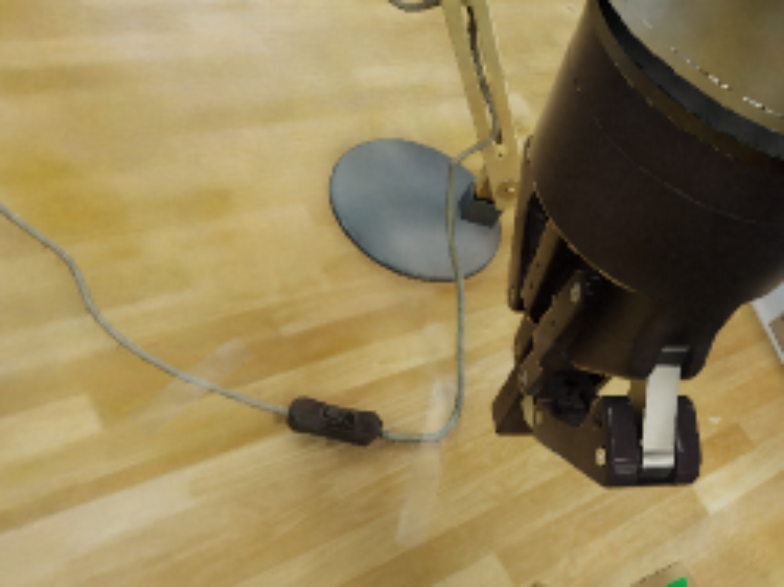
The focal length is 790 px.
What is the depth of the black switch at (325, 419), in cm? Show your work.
True span ~ 6.1 cm
Opposite edges: (288, 411), (382, 432)
Apparent span = sqrt((382 - 288)**2 + (432 - 411)**2) = 96 px
Depth = focal length * true span / apparent span = 790 * 6.1 / 96 = 50.2 cm
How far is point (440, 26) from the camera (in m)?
0.795
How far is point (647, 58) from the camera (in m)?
0.146
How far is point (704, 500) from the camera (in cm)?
61.9
